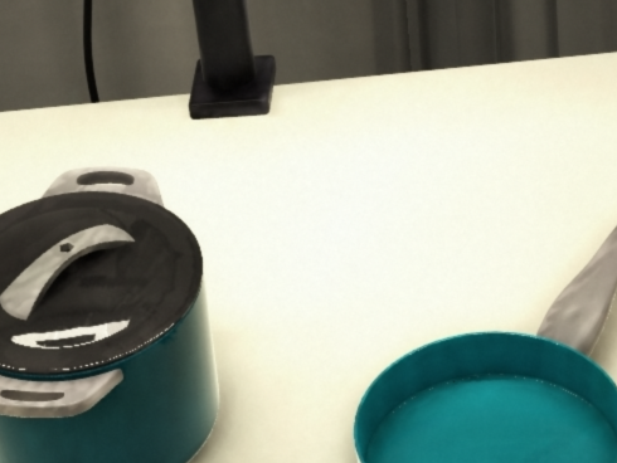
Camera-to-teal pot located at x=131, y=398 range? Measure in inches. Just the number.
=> 36.4
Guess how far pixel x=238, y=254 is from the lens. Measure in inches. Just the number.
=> 42.4
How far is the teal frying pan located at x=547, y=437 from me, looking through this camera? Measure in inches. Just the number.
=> 38.0
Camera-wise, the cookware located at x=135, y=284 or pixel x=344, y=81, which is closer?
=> cookware located at x=135, y=284
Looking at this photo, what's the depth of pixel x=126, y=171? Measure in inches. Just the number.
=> 39.4
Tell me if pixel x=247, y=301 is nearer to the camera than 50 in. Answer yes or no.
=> Yes
